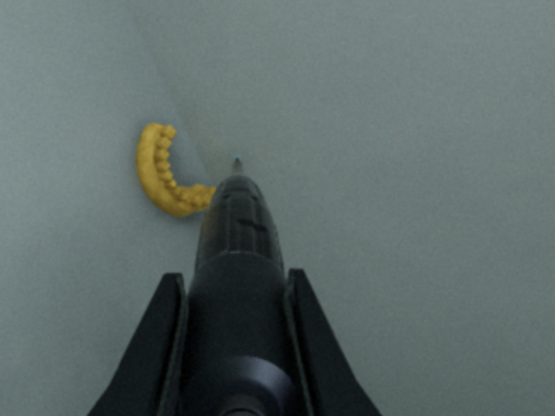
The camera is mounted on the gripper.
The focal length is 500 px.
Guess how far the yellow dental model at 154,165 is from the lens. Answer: About 27.8 centimeters from the camera.
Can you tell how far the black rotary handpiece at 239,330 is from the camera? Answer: Looks like 9.9 centimeters.
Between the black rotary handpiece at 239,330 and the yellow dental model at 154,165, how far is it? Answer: approx 19.5 centimeters
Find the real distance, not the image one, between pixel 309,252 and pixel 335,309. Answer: roughly 4.3 centimeters
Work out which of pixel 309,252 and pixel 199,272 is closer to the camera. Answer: It's pixel 199,272.
